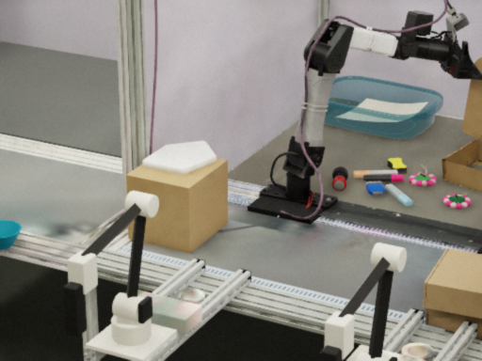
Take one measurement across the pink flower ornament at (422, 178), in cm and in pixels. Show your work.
True size ≈ 7.0 cm
Edges: (409, 178), (435, 178)
Size in pixels = 435 − 409 = 26 px
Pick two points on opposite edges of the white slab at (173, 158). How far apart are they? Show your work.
True size ≈ 18.3 cm
Edges: (142, 162), (215, 154)
Size in pixels = √((215 − 142)² + (162 − 154)²) = 73 px
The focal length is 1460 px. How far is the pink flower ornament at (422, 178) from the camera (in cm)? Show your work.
Depth = focal length × true size ÷ size in pixels = 1460 × 7.0 ÷ 26 = 393.1 cm
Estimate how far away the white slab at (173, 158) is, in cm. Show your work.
Depth = focal length × true size ÷ size in pixels = 1460 × 18.3 ÷ 73 = 366.0 cm
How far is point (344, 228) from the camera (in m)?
3.628
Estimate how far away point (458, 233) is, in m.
3.586
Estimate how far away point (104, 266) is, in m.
3.435
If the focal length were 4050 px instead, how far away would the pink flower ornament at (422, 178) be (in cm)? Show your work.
Depth = focal length × true size ÷ size in pixels = 4050 × 7.0 ÷ 26 = 1090.4 cm
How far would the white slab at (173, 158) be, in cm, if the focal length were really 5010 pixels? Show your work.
Depth = focal length × true size ÷ size in pixels = 5010 × 18.3 ÷ 73 = 1255.9 cm
